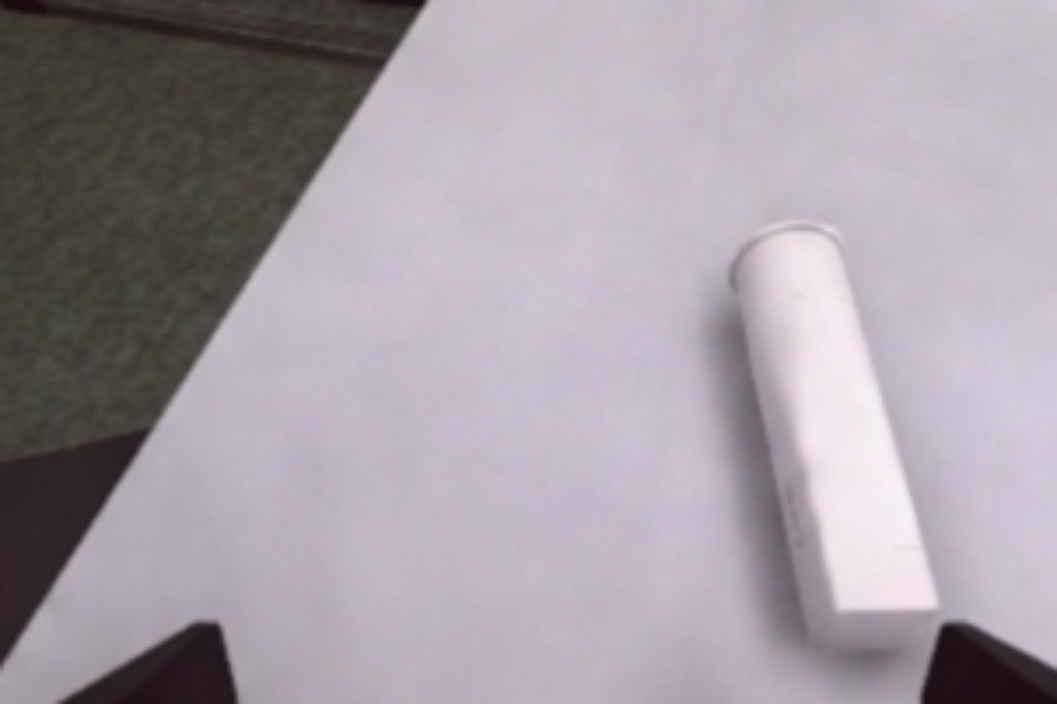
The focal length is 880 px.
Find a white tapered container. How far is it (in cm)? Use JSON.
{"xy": [782, 299], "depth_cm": 17.9}
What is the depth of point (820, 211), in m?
0.228
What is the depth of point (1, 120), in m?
1.300
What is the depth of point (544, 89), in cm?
26.1
